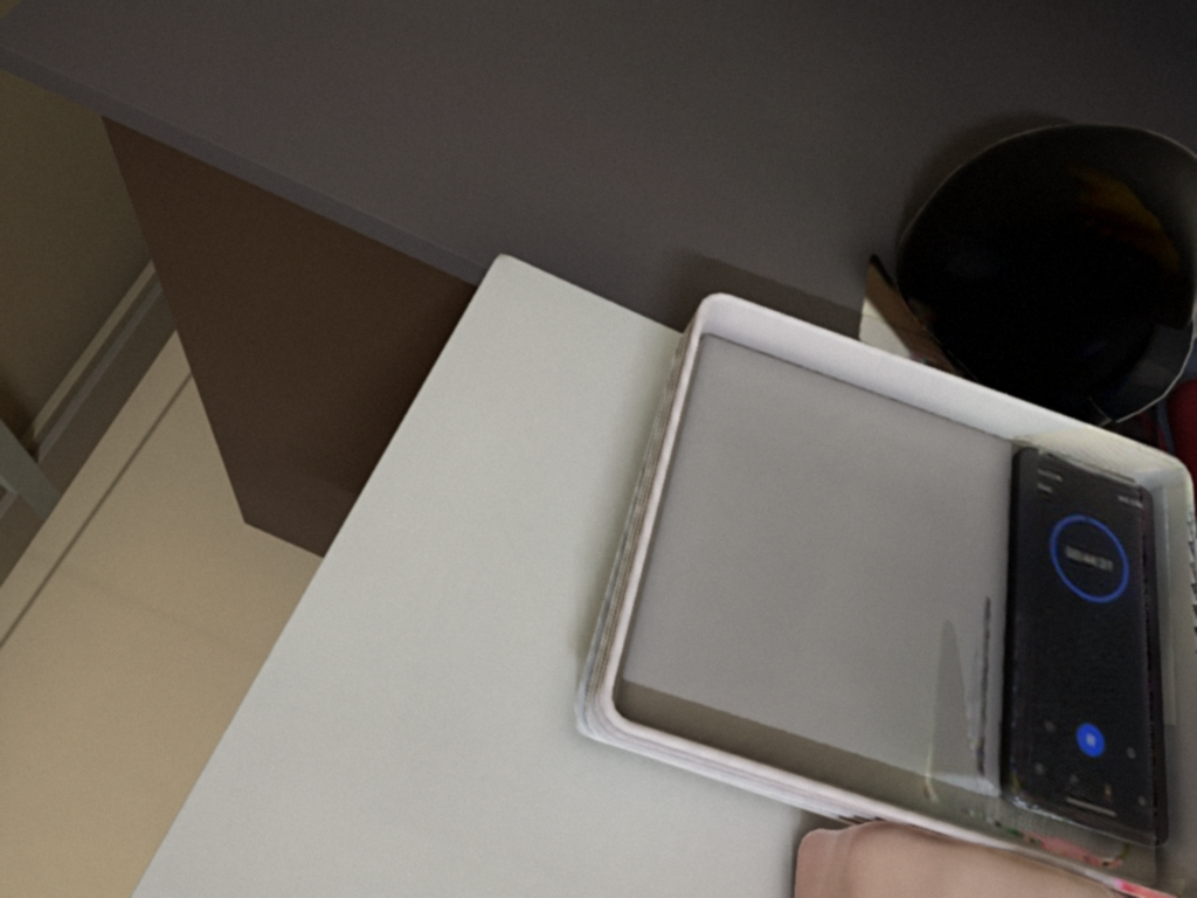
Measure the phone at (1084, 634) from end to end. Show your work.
Physical size ≈ 17.9 cm
Edges: (1084, 465), (1084, 827)
Apparent size = 827 - 465 = 362 px
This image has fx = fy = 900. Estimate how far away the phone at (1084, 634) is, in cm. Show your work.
Depth = focal length × physical size / apparent size = 900 × 17.9 / 362 = 44.5 cm
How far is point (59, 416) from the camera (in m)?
1.17
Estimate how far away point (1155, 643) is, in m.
0.43
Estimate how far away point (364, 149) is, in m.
0.55
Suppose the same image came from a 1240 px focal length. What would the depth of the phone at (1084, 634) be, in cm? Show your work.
Depth = focal length × physical size / apparent size = 1240 × 17.9 / 362 = 61.3 cm
